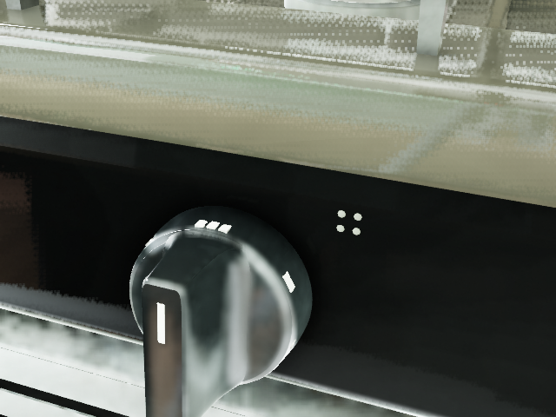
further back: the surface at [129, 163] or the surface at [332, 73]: surface at [129, 163]
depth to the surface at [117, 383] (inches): 9
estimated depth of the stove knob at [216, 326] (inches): 7
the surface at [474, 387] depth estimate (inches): 7
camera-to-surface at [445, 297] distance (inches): 7
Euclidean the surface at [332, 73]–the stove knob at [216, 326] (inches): 3
